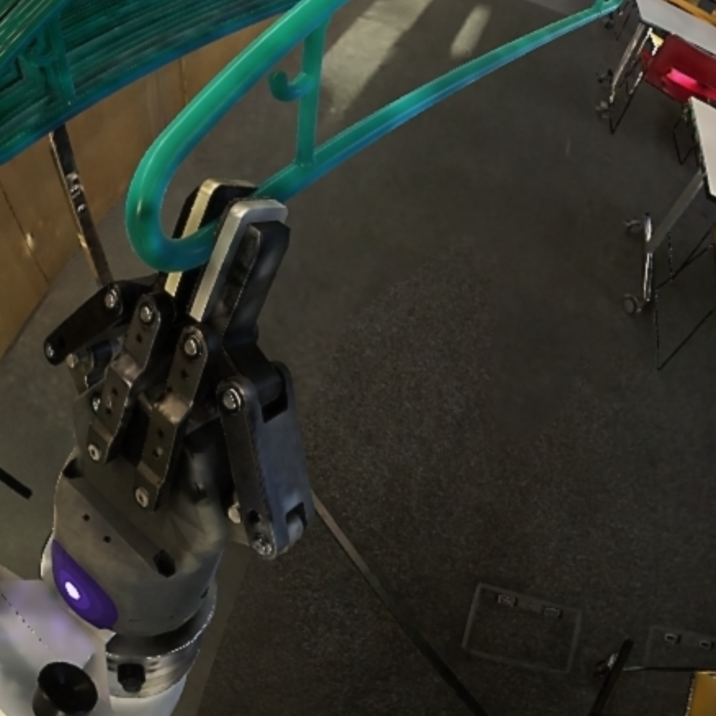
The surface at [293, 15] is at a depth of 4.5in.
The surface at [481, 74] sits 8.6in from the camera.
From the lens, the surface at [84, 703] is about 5.4in away.
The distance between the lens and the surface at [69, 31] is 10.8in.
Looking through the camera, the surface at [187, 264] is about 5.4in away.
The direct distance between the surface at [293, 15] and the surface at [481, 74] works out to 5.3in.
The range from the camera to the surface at [239, 277] is 5.8in.
